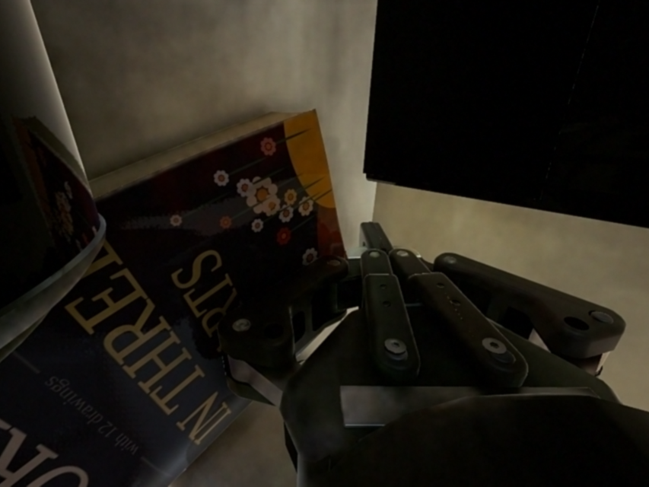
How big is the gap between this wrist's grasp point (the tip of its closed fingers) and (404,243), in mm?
76

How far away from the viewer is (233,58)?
110 millimetres

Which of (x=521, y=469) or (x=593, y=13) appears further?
(x=593, y=13)

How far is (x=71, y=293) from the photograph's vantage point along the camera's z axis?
0.069m

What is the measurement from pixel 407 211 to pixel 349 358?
0.174 m

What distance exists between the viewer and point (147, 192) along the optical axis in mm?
77

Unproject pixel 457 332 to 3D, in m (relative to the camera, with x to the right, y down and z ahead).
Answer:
(0.036, 0.024, 0.082)

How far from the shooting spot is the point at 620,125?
6.8 cm

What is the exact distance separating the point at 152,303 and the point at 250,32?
0.103 metres

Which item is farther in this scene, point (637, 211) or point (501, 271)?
point (501, 271)

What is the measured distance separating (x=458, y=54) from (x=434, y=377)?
0.294 feet

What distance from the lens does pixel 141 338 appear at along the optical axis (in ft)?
0.275

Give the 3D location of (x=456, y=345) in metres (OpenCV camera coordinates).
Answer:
(0.036, 0.028, 0.083)

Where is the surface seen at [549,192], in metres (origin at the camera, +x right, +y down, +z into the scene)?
(0.060, -0.014, 0.080)

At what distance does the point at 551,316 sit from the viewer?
0.307ft

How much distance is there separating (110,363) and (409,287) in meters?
0.096

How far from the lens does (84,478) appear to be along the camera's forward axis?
0.082 m

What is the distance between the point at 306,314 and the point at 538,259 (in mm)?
153

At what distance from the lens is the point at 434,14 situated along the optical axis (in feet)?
0.292

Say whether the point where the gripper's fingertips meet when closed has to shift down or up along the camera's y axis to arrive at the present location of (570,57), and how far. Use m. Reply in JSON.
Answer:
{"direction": "up", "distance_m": 0.040}

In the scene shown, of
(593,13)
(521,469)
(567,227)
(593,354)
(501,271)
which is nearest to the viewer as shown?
(521,469)

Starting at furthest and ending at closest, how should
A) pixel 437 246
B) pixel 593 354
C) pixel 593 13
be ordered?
pixel 437 246, pixel 593 354, pixel 593 13

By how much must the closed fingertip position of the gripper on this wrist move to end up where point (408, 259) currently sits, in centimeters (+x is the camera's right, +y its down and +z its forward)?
(0.9, 1.0, -5.0)

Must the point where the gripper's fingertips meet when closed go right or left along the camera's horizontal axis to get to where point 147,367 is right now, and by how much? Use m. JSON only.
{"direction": "left", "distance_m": 0.078}

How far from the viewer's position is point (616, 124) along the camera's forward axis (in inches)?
2.69

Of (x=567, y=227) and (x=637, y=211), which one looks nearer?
(x=637, y=211)

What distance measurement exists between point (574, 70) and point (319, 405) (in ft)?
0.317
